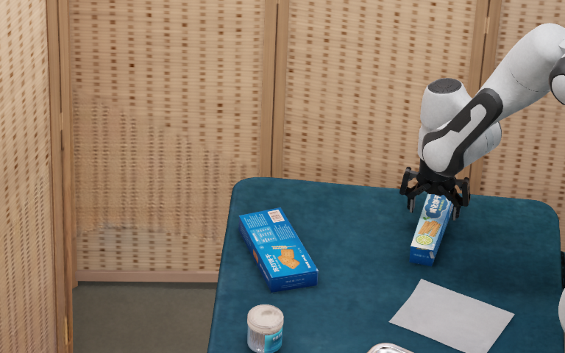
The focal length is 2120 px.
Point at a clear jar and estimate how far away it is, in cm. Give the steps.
Location: (253, 337)
Opposite edges: (247, 339), (281, 340)
Apparent span = √((281 − 247)² + (340 − 339)²) = 34 px
Physical span ≈ 6.9 cm
Depth = focal length × physical span / apparent span = 2120 × 6.9 / 34 = 430.2 cm
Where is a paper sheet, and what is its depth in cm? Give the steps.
Location: (457, 323)
Opposite edges: (406, 301), (498, 336)
Apparent span = √((498 − 406)² + (336 − 301)²) = 98 px
Physical span ≈ 20.8 cm
Depth = focal length × physical span / apparent span = 2120 × 20.8 / 98 = 450.0 cm
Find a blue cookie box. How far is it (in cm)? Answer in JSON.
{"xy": [423, 236], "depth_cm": 447.8}
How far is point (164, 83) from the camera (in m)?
5.099
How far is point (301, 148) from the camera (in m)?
5.229
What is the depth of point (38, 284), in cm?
468.5
